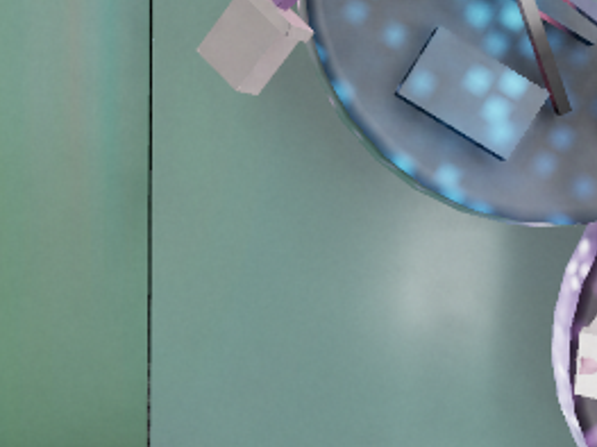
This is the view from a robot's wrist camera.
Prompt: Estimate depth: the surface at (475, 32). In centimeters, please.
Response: 11.6 centimeters

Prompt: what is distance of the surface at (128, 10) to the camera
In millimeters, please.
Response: 129 millimeters

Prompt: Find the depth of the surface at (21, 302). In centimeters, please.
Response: 13.5 centimeters

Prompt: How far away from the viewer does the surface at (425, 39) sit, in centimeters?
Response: 11.5 centimeters

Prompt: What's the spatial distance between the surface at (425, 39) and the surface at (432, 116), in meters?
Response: 0.006 meters

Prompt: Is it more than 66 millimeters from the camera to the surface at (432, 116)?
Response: yes

